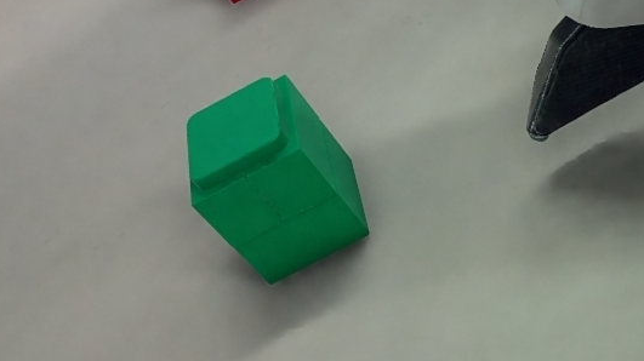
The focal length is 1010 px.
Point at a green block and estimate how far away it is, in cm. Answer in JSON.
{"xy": [279, 212], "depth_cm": 26.2}
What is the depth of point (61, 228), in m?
0.339
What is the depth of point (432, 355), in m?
0.240
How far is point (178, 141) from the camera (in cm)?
34.3
